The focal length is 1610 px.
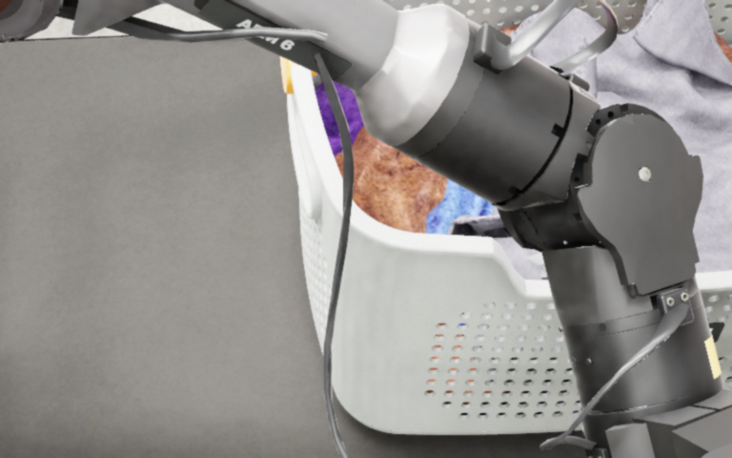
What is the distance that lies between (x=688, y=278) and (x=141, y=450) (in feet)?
1.252

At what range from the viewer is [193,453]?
2.931 feet

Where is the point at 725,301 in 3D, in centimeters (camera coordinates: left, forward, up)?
(-18.1, 80.9, -3.7)

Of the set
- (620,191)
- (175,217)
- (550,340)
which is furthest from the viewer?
(175,217)

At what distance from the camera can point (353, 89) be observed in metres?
0.598

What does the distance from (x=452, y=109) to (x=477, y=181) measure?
36 millimetres

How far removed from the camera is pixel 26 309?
0.949 meters

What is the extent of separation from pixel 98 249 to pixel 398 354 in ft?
0.787

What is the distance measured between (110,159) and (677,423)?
520 millimetres

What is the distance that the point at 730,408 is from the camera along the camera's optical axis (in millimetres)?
605

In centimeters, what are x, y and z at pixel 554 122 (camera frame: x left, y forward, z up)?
(-7.0, 60.3, 4.0)

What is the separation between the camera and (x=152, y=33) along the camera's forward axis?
58.2 cm

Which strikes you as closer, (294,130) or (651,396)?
(651,396)

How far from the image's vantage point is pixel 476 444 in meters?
0.905

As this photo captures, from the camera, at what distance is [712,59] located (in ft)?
3.143

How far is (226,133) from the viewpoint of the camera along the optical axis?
104.1 cm

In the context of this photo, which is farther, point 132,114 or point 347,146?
point 132,114
